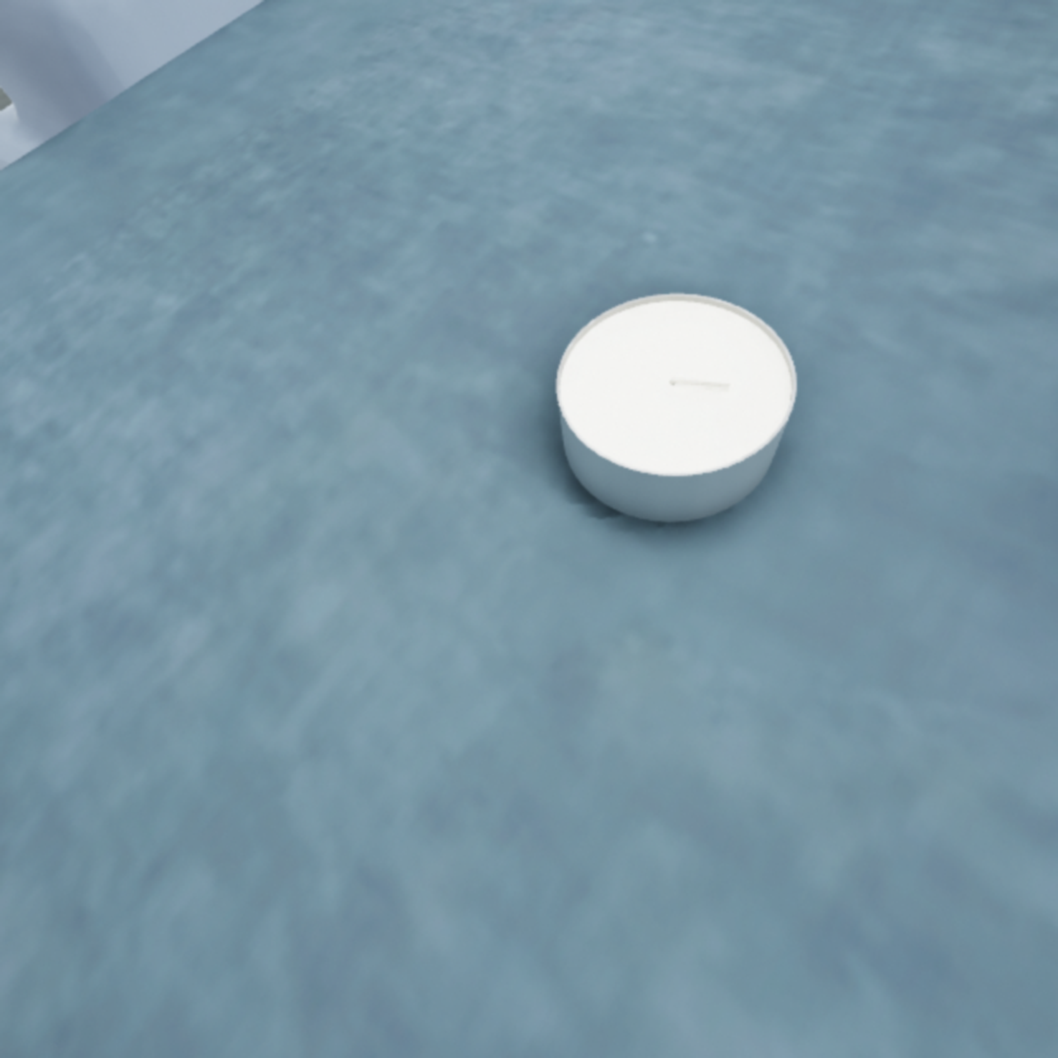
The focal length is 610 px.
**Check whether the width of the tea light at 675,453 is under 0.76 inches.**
no

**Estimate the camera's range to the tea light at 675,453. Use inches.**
approximately 3.7 inches

